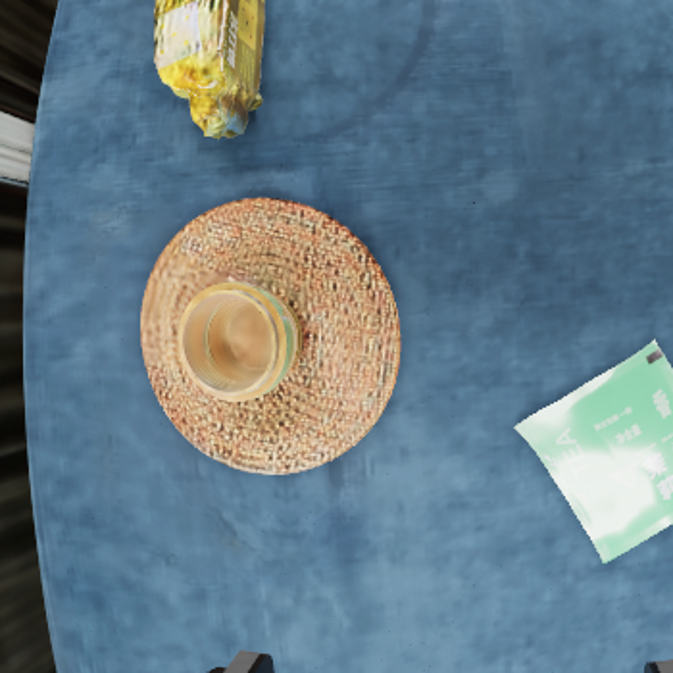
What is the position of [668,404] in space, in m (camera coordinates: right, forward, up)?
(0.174, 0.335, -0.042)

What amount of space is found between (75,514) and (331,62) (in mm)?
328

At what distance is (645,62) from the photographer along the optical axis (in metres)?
0.33

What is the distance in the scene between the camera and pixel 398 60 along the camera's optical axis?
14.10 inches

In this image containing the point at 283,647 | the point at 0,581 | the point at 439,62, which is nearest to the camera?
the point at 439,62

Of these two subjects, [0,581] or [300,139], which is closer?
[300,139]

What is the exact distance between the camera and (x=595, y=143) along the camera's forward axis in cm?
33.6

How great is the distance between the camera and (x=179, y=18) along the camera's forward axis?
0.34 m

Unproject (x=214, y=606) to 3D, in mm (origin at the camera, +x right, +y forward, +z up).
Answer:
(-82, 409, -170)

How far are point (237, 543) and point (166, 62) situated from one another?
27.5 centimetres

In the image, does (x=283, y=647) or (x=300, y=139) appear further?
(x=283, y=647)

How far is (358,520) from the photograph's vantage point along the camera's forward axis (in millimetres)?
382

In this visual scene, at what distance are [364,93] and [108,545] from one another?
1.065 feet

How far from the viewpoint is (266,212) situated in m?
0.38

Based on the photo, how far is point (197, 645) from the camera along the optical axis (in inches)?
16.32

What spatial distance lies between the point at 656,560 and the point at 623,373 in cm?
11.4

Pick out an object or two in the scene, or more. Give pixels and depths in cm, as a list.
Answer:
- yellow biscuit pack (224, 4): 33.2 cm
- green sachet (637, 443): 33.8 cm

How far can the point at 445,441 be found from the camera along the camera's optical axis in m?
0.37
